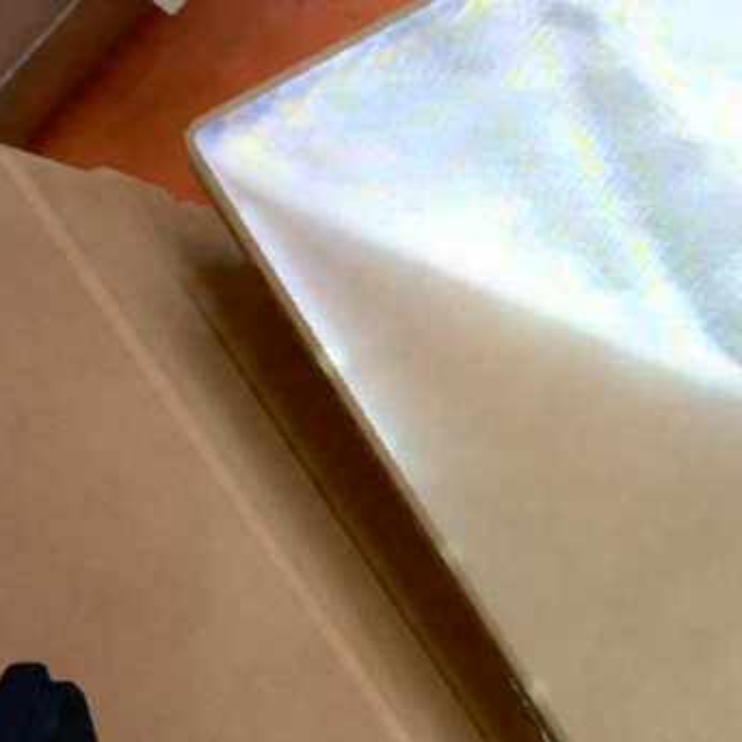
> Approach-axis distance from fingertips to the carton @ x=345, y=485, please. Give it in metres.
Approx. 0.158 m.
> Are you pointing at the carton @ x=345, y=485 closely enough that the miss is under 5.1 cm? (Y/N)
N.
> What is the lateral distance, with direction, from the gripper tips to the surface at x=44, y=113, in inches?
Roughly 7.0 in left for the surface at x=44, y=113.
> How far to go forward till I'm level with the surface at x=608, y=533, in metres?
About 0.076 m.
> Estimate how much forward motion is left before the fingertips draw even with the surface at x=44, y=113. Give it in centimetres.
Around 34.2 cm forward.
